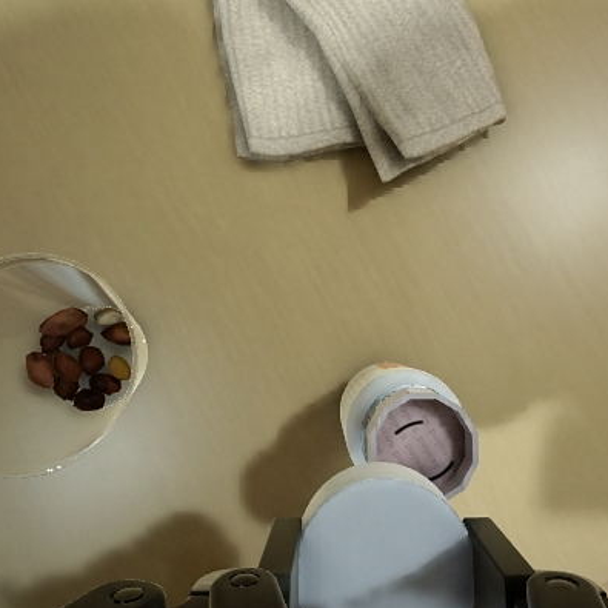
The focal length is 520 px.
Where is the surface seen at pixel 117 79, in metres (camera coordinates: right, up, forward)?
(-0.105, 0.127, 0.290)

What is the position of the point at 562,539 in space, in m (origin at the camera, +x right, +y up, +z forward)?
(0.134, -0.121, 0.268)

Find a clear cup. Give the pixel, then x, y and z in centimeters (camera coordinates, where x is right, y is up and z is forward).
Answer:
[5, 437], at (-12.8, -5.7, 23.5)

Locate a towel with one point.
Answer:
(397, 30)

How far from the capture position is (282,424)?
0.276m

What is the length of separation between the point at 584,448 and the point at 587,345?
2.14 inches

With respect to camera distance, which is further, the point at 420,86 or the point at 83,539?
the point at 83,539

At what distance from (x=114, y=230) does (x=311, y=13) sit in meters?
0.155

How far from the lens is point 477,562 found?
12.0 cm

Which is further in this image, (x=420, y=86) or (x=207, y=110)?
(x=207, y=110)

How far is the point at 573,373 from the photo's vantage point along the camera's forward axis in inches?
10.73

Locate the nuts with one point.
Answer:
(62, 330)

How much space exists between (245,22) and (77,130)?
0.110m

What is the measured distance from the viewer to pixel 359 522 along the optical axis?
4.99 inches

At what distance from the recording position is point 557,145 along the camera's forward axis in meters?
0.281

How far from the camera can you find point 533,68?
284 mm

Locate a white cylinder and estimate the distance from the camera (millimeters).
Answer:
(360, 584), 126 millimeters

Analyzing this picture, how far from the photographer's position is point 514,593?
0.099 metres

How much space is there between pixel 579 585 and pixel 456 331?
7.55 inches

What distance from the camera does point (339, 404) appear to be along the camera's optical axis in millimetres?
275

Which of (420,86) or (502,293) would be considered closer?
(420,86)

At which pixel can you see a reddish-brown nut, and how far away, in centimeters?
(43, 368), 26.4 centimeters
